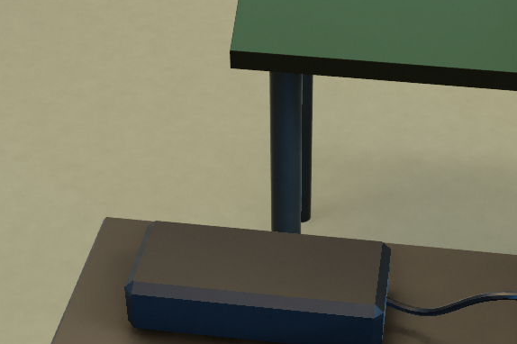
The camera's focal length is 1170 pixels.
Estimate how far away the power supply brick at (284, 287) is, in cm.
63.0
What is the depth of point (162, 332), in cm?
64.8
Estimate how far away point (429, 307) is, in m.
0.664
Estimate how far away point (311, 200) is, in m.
1.865
